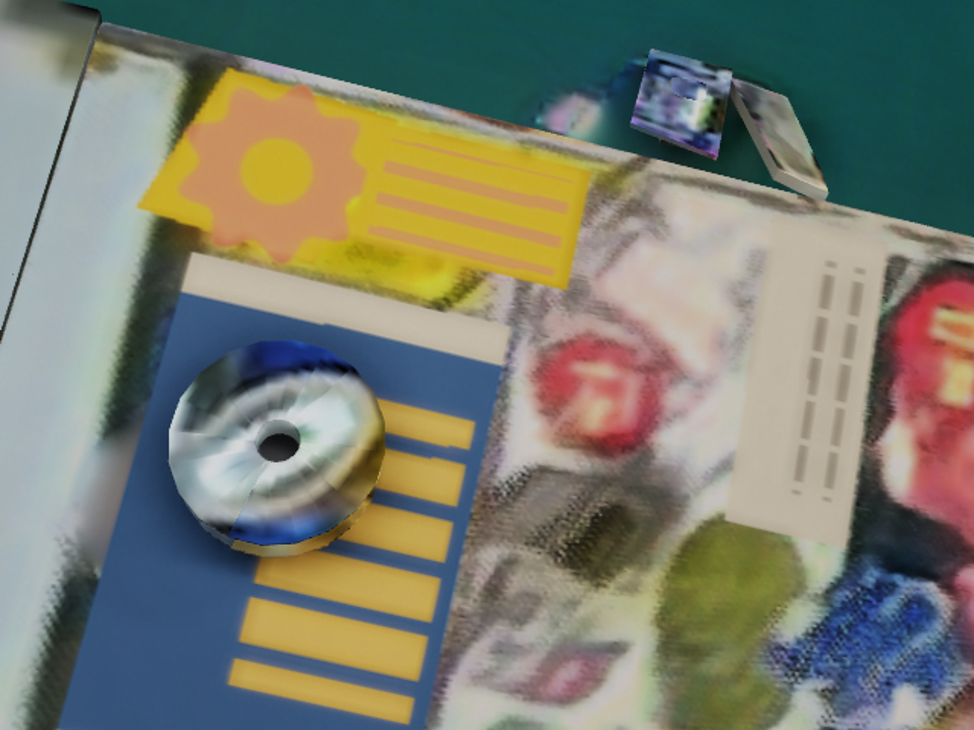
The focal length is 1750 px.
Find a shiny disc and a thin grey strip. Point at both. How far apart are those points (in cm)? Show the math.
Shiny disc: pixel (261, 406), depth ≈ 31.2 cm
Thin grey strip: pixel (767, 107), depth ≈ 37.7 cm
Offset in the image plane ≈ 11.9 cm
Depth offset = 37.7 - 31.2 = 6.5 cm
Total distance = √(offset in the image plane² + depth offset²) = √(11.9² + 6.5²) = 13.6 cm
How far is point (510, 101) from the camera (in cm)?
37.9
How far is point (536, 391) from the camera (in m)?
0.334
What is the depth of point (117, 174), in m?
0.337
